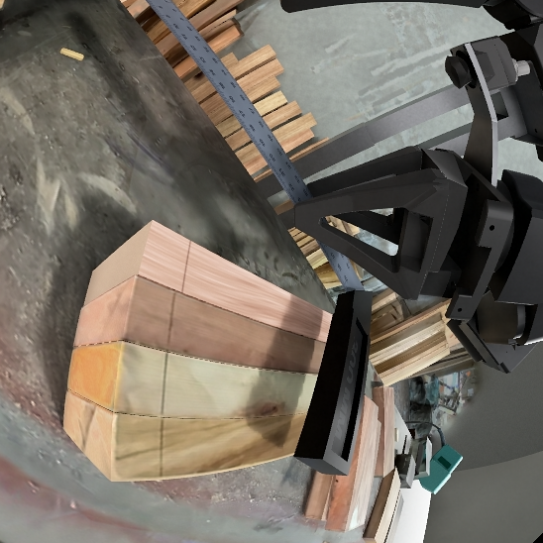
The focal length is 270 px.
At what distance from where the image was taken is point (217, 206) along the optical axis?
260mm

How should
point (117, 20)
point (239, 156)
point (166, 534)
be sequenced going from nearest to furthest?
point (166, 534)
point (117, 20)
point (239, 156)

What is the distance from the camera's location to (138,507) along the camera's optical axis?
11.3cm

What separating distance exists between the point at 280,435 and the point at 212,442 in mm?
46

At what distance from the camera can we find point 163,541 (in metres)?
0.112

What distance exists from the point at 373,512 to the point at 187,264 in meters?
0.570

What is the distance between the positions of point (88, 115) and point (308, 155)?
456 mm

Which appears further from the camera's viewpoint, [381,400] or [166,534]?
[381,400]

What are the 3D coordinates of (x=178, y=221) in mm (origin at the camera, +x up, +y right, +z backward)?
(41, -77, -215)

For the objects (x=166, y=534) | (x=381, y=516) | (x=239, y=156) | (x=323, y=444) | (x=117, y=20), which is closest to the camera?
(x=323, y=444)

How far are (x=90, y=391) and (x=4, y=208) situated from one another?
118 millimetres

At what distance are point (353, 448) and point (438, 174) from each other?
0.133 metres

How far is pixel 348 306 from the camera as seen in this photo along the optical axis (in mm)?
159

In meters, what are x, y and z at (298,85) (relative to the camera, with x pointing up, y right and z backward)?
(1.006, 0.158, -1.243)

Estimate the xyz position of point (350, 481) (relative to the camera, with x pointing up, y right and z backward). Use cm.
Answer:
(-24.0, 9.1, -24.0)

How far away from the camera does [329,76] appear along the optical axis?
1.164 metres

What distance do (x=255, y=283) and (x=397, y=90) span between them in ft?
4.900

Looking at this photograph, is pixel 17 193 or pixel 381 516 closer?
pixel 17 193

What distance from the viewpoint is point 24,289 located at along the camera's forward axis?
0.106 m

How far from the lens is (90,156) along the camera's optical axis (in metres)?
0.156

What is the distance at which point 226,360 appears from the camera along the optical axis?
0.113 metres

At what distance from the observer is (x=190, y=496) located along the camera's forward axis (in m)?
0.145
